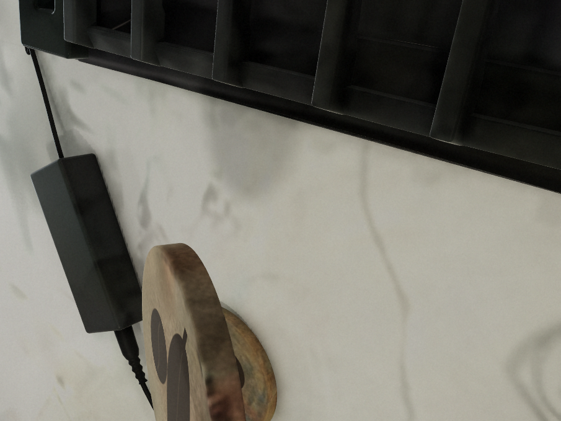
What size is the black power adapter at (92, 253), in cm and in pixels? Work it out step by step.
True span ≈ 12.5 cm
Endpoints: (60, 158), (119, 330)
Apparent span = √((119 − 60)² + (330 − 158)²) = 182 px
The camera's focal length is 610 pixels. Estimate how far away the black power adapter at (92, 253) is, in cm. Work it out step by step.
Distance from the camera = focal length × true span ÷ apparent span = 610 × 12.5 ÷ 182 = 41.9 cm
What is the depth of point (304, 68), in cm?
30.1
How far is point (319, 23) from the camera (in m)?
0.314
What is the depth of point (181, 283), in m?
0.172
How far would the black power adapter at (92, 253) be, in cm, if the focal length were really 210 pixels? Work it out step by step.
Distance from the camera = focal length × true span ÷ apparent span = 210 × 12.5 ÷ 182 = 14.4 cm
